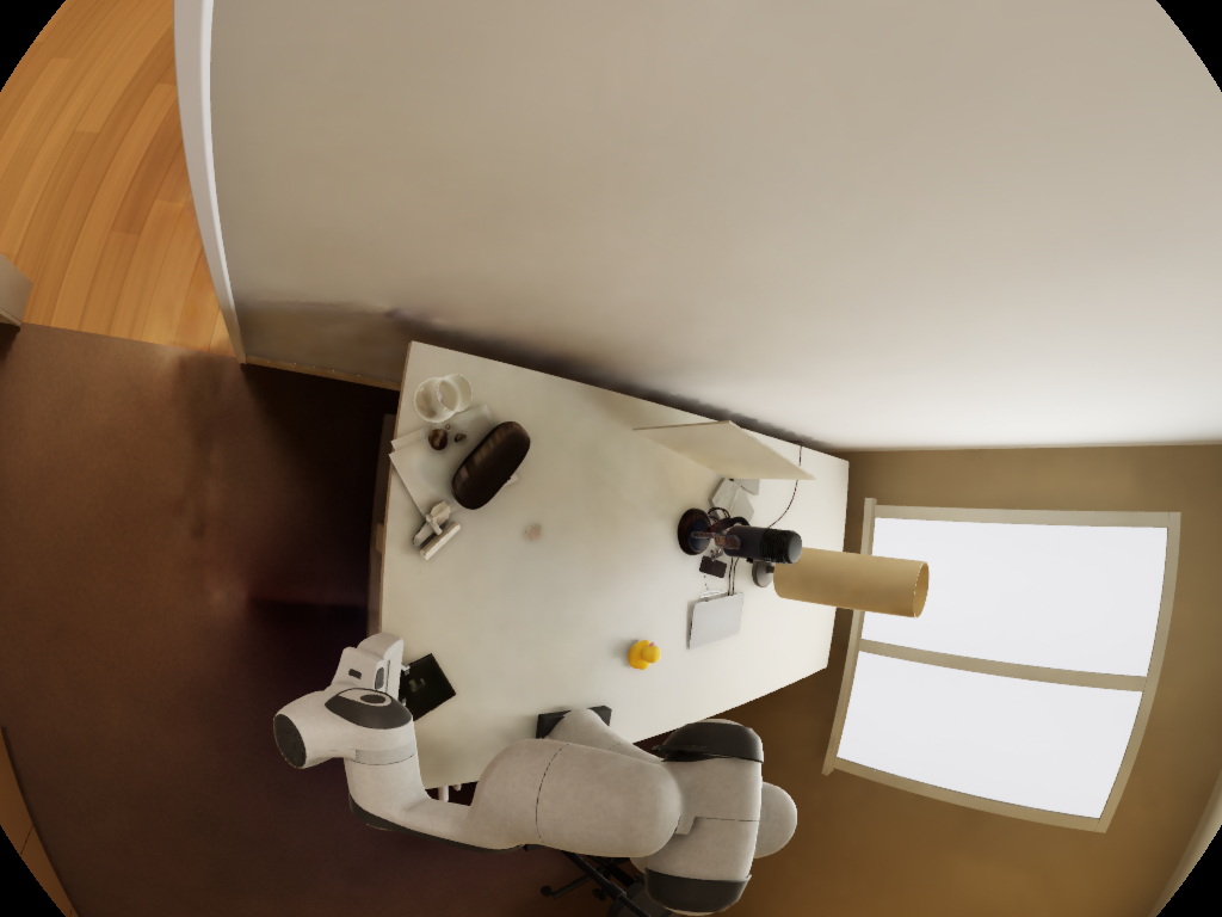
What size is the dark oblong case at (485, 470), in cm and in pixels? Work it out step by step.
Physical size: about 16.6 cm
Edges: (455, 500), (525, 431)
Size in the image = sqrt((525 - 455)^2 + (500 - 431)^2) = 98 px
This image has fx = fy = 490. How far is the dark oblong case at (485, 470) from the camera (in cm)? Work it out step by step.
Distance = focal length * physical size / size in the image = 490 * 16.6 / 98 = 83.0 cm
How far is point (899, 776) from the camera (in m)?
1.401
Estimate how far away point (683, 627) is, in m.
1.142
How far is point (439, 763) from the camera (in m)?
0.747
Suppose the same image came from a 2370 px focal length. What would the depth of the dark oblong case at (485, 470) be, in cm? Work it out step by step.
Distance = focal length * physical size / size in the image = 2370 * 16.6 / 98 = 401.4 cm
